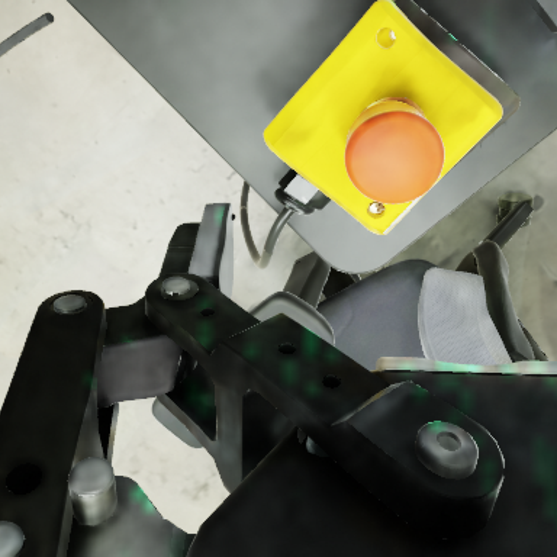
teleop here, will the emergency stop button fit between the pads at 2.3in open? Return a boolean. True
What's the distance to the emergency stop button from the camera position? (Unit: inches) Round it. Approximately 9in.
